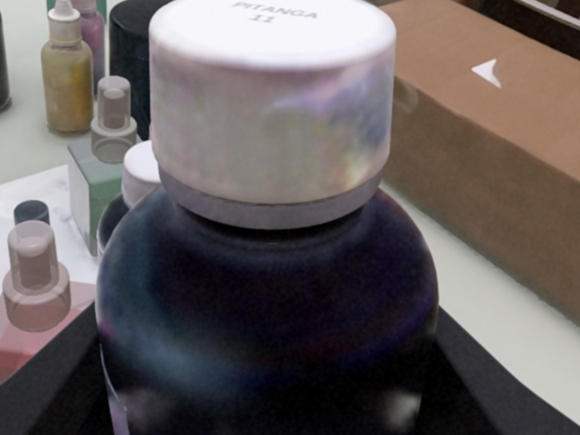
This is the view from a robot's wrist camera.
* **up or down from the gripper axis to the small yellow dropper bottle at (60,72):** Down
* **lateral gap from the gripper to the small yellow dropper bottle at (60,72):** Left 0.132 m
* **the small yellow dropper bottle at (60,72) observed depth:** 0.371 m
